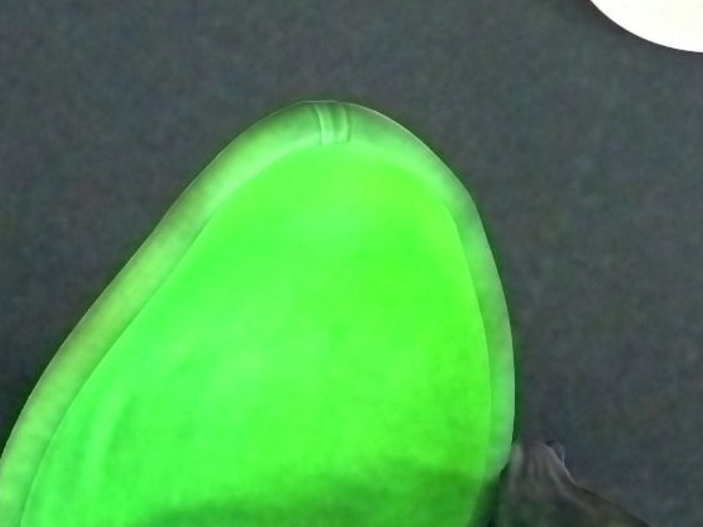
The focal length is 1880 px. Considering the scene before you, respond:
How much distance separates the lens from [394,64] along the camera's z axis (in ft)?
0.751

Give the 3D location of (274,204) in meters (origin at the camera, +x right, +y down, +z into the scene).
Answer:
(-0.004, -0.003, 0.105)

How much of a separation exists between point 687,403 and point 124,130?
0.306ft

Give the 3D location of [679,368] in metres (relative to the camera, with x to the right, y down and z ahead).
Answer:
(0.046, 0.014, 0.268)

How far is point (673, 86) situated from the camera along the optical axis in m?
0.235

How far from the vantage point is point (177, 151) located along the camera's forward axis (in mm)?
235

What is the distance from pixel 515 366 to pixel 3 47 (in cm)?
8.7

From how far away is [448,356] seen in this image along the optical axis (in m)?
0.120

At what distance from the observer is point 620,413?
273 mm

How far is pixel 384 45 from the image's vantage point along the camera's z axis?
0.227 meters

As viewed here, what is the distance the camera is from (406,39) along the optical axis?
227mm

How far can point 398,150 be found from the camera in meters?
0.105

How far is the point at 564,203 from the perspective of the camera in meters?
0.246

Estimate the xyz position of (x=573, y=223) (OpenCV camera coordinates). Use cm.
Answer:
(2.9, -0.5, 24.9)

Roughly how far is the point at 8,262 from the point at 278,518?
118 millimetres
